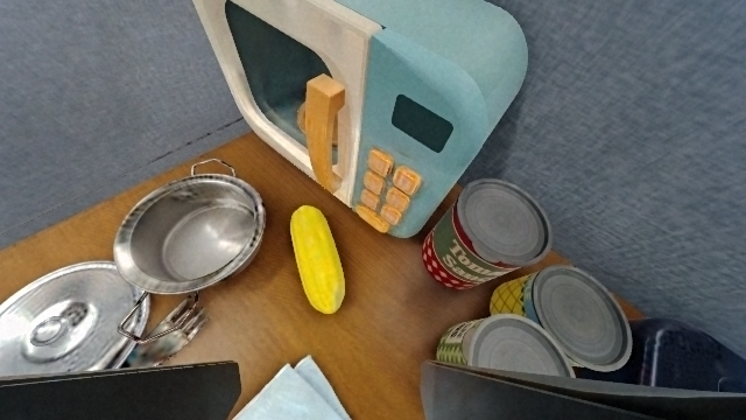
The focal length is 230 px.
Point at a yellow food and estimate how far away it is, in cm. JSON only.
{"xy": [310, 221], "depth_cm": 18.6}
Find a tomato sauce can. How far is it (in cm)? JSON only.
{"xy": [499, 228], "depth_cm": 14.8}
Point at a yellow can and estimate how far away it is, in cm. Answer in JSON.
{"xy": [604, 321], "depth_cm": 15.2}
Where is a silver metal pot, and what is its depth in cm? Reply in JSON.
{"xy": [213, 210], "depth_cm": 20.7}
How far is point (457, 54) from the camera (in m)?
0.10
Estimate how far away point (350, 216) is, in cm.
22.5
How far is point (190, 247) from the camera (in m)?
0.19
